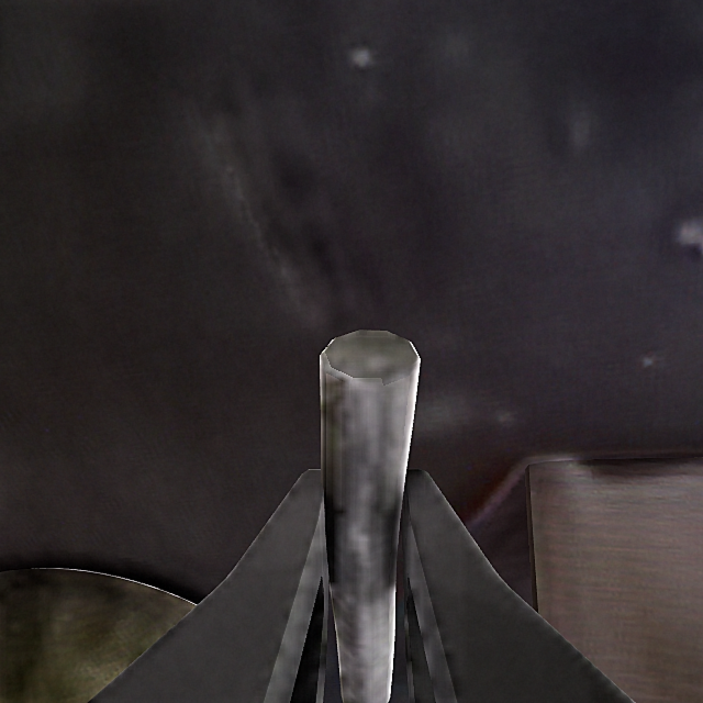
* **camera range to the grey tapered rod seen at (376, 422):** 3.6 inches
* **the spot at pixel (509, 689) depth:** 2.4 inches
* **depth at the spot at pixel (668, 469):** 11.2 inches
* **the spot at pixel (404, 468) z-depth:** 4.1 inches
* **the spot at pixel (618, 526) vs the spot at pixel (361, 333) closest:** the spot at pixel (361, 333)
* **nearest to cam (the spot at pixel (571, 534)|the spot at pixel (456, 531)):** the spot at pixel (456, 531)
